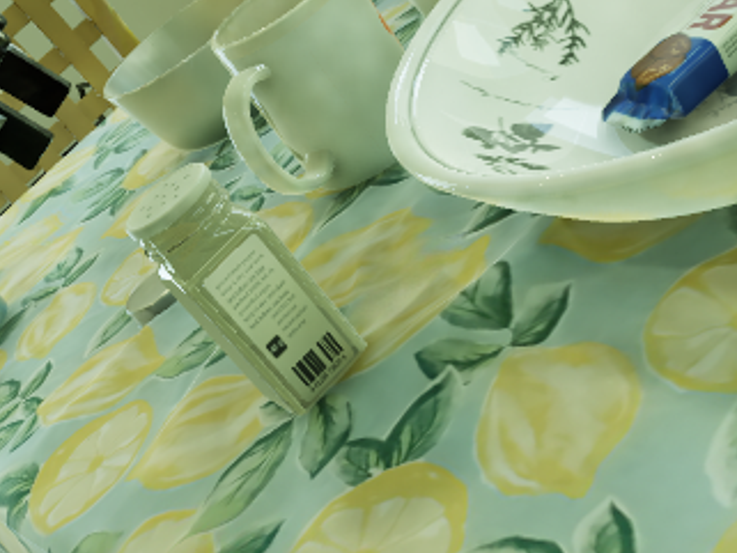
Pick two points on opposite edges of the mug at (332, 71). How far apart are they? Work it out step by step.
True span ≈ 10.5 cm
Edges: (229, 139), (392, 32)
Span in pixels = √((392 - 229)² + (139 - 32)²) = 195 px
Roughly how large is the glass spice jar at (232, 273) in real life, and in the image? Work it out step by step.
True span ≈ 10.6 cm
Edges: (155, 188), (333, 385)
Span in pixels = √((333 - 155)² + (385 - 188)²) = 266 px
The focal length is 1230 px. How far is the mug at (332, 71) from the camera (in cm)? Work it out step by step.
Depth = focal length × true span / span in pixels = 1230 × 10.5 / 195 = 66.2 cm
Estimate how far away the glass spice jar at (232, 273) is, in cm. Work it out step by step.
Depth = focal length × true span / span in pixels = 1230 × 10.6 / 266 = 49.0 cm
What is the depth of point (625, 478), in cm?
37.7
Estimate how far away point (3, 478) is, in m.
0.63
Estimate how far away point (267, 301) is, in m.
0.49
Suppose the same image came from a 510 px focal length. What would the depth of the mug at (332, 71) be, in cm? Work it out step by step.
Depth = focal length × true span / span in pixels = 510 × 10.5 / 195 = 27.5 cm
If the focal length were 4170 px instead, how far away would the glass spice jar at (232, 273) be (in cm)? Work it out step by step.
Depth = focal length × true span / span in pixels = 4170 × 10.6 / 266 = 166.2 cm
